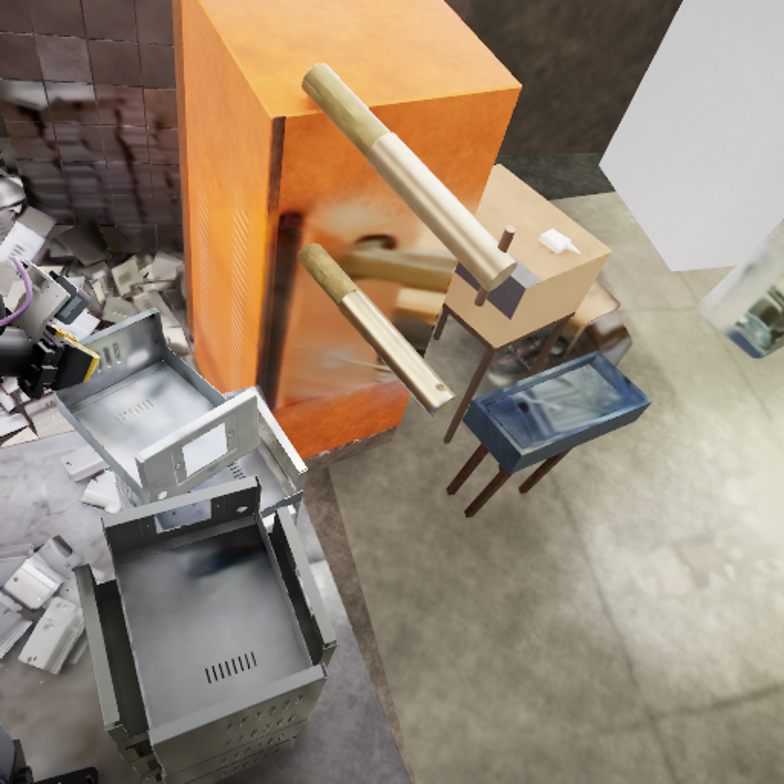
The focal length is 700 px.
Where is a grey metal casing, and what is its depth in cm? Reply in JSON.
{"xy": [207, 421], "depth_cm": 77.9}
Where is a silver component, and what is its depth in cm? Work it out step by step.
Position in the image: (32, 582)
Opposite edges: (16, 570), (47, 598)
Size in pixels = √((47 − 16)² + (598 − 570)²) = 42 px
Actual size ≈ 6.1 cm
Depth = focal length × actual size / size in pixels = 700 × 6.1 / 42 = 101.7 cm
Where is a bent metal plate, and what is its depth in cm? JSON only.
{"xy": [57, 639], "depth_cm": 95.5}
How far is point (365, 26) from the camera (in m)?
1.26
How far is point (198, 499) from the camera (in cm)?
68.8
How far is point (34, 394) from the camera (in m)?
0.78
